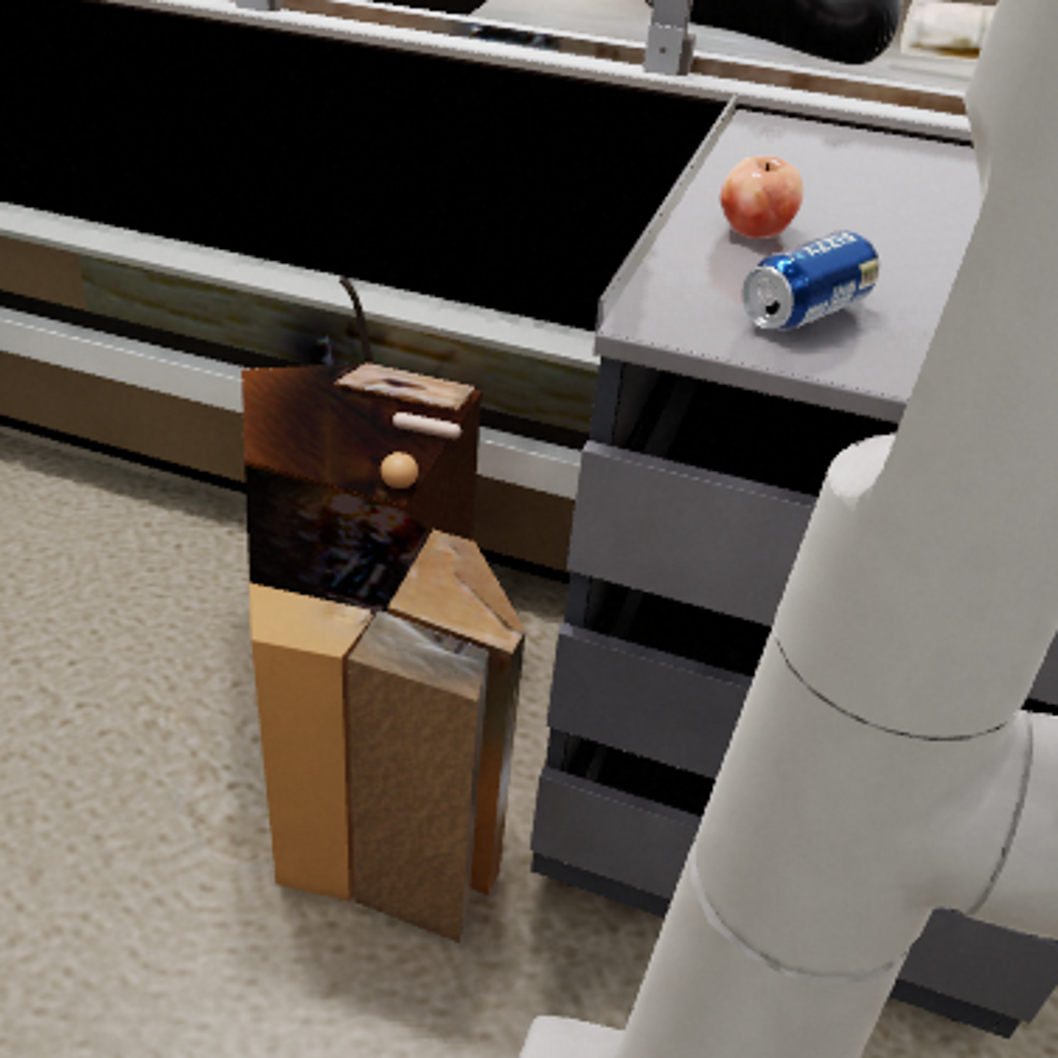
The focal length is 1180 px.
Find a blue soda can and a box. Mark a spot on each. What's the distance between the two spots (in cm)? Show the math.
Blue soda can: at (767, 298), depth ~ 102.1 cm
Box: at (422, 823), depth ~ 141.3 cm
Gap across the image ~ 61.7 cm
Depth gap = 141.3 - 102.1 = 39.2 cm
Distance = sqrt(gap across the image**2 + depth gap**2) = sqrt(61.7**2 + 39.2**2) = 73.1 cm
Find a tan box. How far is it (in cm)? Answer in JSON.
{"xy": [453, 596], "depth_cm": 136.5}
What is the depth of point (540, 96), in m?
1.589
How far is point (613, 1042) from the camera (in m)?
1.125
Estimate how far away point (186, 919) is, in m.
1.556
